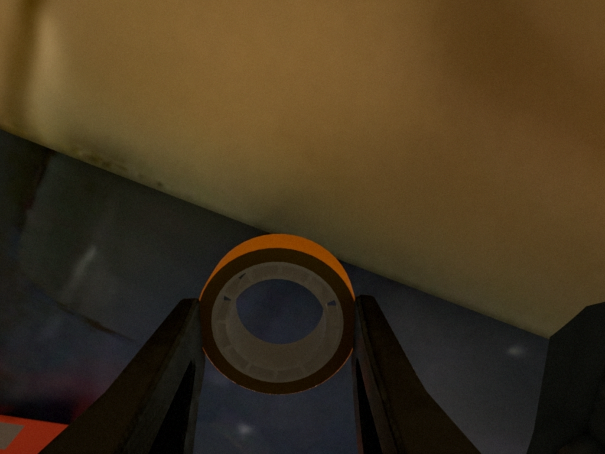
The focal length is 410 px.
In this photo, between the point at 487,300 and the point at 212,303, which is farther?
the point at 487,300

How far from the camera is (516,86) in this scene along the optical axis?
0.118m

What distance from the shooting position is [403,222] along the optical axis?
0.434 ft

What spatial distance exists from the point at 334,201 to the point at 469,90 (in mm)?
50

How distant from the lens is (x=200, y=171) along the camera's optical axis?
12.7 cm

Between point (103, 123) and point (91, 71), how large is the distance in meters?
0.015

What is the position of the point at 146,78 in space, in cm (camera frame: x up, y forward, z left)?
(4.2, 11.7, 4.4)

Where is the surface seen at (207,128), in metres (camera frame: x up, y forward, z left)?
(0.029, 0.122, 0.028)

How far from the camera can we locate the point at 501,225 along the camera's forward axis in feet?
0.435

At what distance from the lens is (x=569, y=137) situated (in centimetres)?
12.3

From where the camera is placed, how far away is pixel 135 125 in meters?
0.122

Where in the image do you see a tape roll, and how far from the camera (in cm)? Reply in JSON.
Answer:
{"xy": [321, 360], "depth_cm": 11.2}

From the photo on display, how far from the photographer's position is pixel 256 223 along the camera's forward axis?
13.2cm

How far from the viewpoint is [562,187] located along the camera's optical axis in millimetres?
128

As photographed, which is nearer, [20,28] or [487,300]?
[20,28]

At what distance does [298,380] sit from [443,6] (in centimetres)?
10.8
